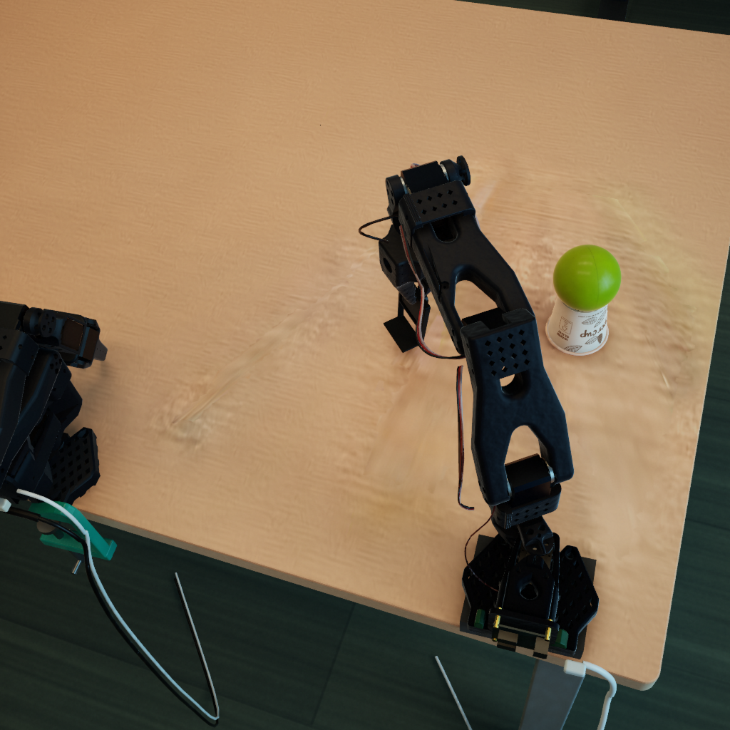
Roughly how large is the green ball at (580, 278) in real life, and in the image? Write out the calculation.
Real size: about 6.1 cm
Edge pixels: (553, 278), (621, 278)
Apparent size = 621 - 553 = 68 px
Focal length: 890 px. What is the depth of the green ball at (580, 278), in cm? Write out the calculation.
Distance from the camera = focal length * real size / apparent size = 890 * 6.1 / 68 = 79.8 cm
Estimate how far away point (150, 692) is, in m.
1.470
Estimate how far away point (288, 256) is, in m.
0.997
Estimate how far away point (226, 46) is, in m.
1.219
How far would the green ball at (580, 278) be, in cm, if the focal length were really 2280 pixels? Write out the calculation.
Distance from the camera = focal length * real size / apparent size = 2280 * 6.1 / 68 = 204.5 cm
